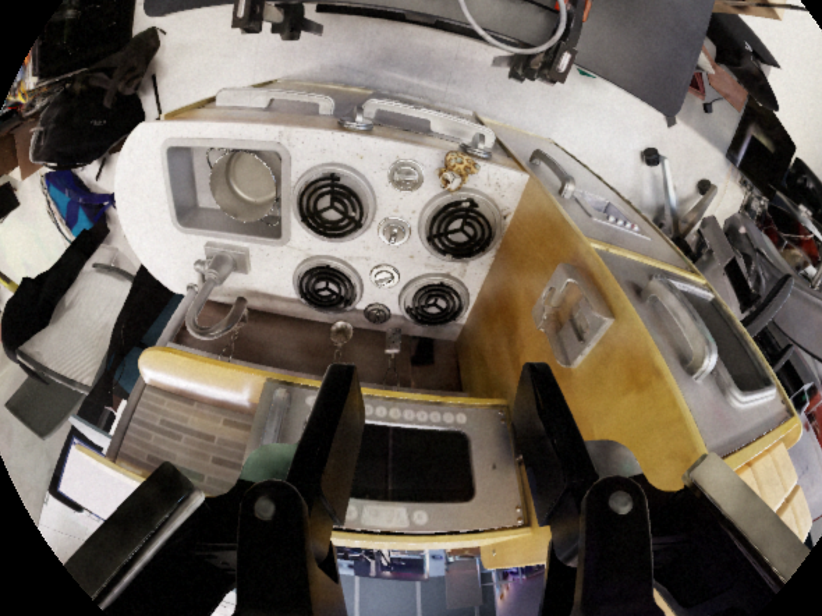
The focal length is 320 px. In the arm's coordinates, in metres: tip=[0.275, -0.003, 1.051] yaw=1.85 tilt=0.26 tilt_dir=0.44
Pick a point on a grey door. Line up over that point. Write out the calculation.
Grey door: pixel (695, 363)
Going straight down, the gripper lands at: (418, 84)
Error right in the picture ≈ 0.205 m
Error up in the picture ≈ -0.091 m
Picture right, in the arm's axes = (cos(yaw), sin(yaw)) = (cos(1.85), sin(1.85)) = (-0.276, 0.961)
Picture up, in the arm's axes = (-sin(yaw), cos(yaw)) = (-0.961, -0.276)
Move = error right * picture right + error up * picture up = 0.205 * (-0.276, 0.961) + (-0.091) * (-0.961, -0.276) = (0.031, 0.222) m
New position = tip + move = (0.275, -0.003) + (0.031, 0.222) = (0.306, 0.219) m
Length of the move = sqrt(0.031^2 + 0.222^2) = 0.224 m
Lined up to begin with (within 0.02 m)? 0.224 >= 0.02, so no
